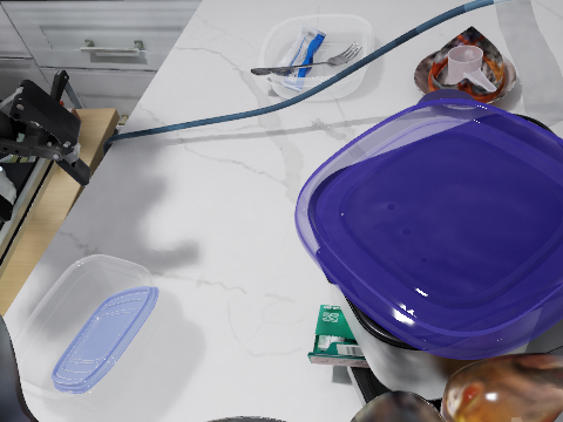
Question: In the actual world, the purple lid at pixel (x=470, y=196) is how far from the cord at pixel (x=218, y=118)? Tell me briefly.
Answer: 47.8 cm

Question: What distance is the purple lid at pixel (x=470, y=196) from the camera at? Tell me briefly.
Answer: Looks like 33.9 cm.

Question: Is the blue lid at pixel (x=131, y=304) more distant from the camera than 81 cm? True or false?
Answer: false

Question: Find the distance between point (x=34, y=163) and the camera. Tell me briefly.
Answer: Close to 107.7 cm.

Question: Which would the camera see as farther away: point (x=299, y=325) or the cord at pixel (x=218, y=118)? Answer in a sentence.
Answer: That would be the cord at pixel (x=218, y=118).

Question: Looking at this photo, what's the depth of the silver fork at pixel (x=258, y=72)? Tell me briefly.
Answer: Roughly 79.4 cm from the viewpoint.

